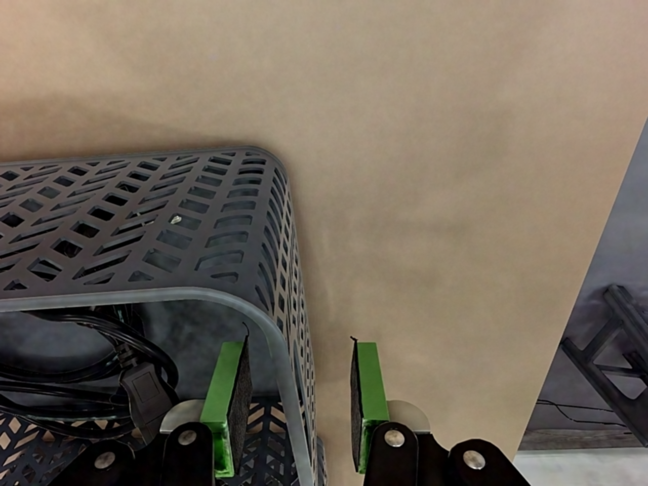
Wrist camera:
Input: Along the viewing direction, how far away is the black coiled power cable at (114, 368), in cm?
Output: The depth is 28.8 cm.
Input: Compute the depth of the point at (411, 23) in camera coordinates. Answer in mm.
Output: About 182 mm from the camera.
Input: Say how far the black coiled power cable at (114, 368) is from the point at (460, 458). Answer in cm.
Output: They're about 26.8 cm apart.
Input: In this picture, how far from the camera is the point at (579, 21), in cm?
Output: Somewhere near 18.2 cm.
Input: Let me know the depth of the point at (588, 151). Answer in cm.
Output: Looks like 21.6 cm.
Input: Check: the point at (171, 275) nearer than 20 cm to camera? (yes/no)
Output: yes
